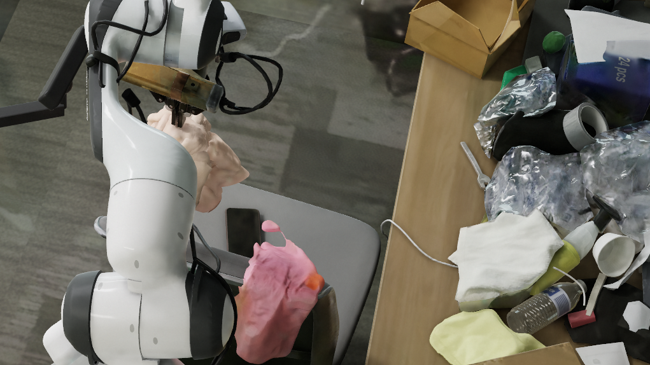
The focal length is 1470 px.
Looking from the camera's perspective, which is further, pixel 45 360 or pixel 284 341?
pixel 45 360

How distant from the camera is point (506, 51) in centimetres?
343.3

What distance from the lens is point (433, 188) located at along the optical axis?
10.291 ft

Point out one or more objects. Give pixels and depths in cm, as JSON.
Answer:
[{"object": "white cup", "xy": [615, 248], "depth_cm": 300.7}, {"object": "white sheet", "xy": [594, 46], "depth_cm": 329.6}, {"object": "white cloth", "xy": [493, 280], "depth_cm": 289.7}, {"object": "plastic water bottle", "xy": [542, 311], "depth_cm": 289.0}, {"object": "plastic bag", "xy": [542, 101], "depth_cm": 317.2}]

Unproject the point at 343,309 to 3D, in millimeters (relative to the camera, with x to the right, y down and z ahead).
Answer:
(39, 265, 3074)

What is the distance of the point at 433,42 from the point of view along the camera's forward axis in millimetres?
3367

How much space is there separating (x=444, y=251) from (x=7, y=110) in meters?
1.041

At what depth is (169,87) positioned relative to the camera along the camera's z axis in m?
2.077

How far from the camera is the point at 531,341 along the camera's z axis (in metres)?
2.871

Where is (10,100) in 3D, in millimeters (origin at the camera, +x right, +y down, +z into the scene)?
(-873, -227, 4085)

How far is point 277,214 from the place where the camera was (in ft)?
10.608

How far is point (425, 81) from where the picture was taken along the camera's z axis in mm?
3340

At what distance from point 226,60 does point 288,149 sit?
80.20 inches

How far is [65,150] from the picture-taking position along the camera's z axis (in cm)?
399.3

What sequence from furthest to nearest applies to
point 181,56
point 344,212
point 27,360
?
point 344,212
point 27,360
point 181,56

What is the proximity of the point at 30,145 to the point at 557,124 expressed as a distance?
5.080 ft

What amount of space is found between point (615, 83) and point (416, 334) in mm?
767
